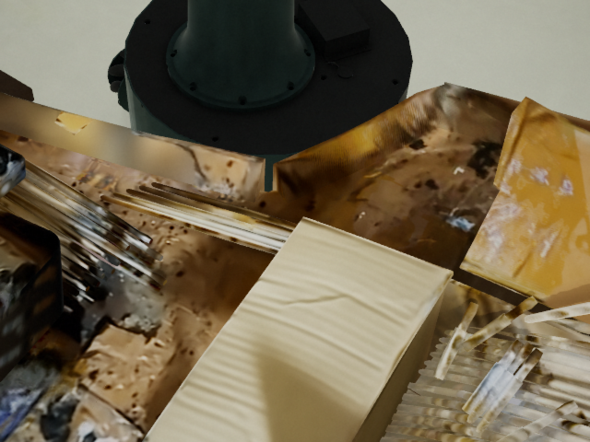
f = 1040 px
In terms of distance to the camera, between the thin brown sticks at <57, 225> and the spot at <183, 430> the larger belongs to the thin brown sticks at <57, 225>.
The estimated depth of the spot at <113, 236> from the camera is 83 cm.
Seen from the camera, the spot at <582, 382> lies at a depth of 60 cm.
